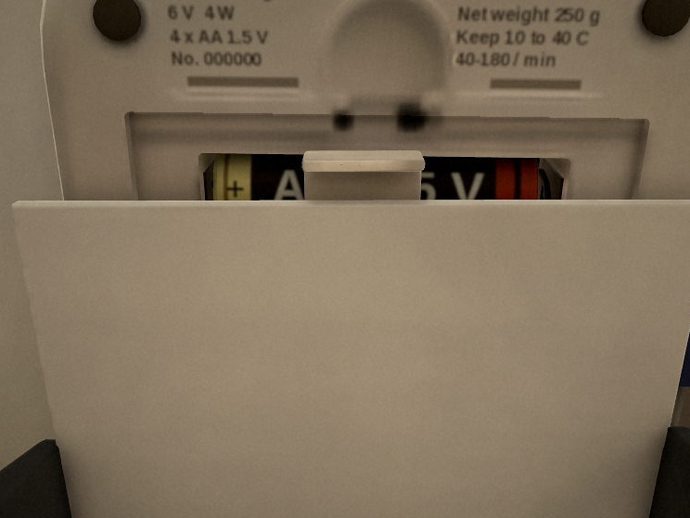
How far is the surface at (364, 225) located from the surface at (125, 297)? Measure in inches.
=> 1.0 inches
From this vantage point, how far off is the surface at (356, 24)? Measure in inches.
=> 3.6 inches
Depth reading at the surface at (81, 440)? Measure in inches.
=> 3.2 inches
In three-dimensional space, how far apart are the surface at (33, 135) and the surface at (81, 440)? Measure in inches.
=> 4.1 inches
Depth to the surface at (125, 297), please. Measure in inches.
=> 2.9 inches
